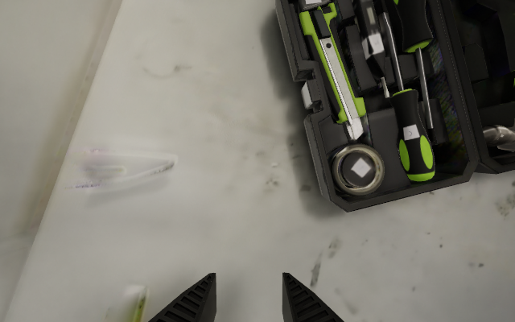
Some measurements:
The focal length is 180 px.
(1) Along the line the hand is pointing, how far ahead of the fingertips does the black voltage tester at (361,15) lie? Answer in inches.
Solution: 3.0 in
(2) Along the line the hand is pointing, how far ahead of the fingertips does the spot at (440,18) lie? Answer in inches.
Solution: 2.9 in
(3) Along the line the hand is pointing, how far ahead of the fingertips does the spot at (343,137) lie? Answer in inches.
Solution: 2.8 in
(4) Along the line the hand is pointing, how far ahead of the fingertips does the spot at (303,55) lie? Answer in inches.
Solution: 2.8 in
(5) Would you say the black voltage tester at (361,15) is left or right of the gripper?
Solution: Right
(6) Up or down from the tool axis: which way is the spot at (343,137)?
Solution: Up
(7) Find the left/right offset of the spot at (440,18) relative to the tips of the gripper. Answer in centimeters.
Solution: Right: 18.6 cm
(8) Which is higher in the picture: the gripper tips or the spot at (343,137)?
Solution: The spot at (343,137)
